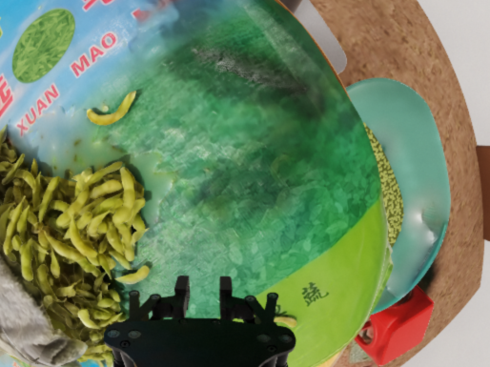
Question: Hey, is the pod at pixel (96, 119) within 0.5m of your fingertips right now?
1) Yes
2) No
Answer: 1) Yes

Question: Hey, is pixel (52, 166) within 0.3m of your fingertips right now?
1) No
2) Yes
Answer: 2) Yes

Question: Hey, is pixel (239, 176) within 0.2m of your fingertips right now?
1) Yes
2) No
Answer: 1) Yes

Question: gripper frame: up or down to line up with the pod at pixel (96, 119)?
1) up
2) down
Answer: 1) up

